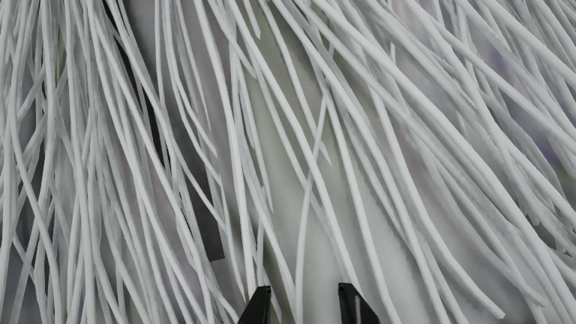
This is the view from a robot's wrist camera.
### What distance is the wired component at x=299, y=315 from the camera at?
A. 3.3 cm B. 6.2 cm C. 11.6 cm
C

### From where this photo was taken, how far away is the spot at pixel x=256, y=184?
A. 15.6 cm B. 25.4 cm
A

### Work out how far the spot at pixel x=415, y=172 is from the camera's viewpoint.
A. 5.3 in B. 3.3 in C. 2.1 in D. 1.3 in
A

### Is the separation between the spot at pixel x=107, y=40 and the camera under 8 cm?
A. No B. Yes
A

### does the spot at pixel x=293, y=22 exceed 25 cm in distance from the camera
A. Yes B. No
B

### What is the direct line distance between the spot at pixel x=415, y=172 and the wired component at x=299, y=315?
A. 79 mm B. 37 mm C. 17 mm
A

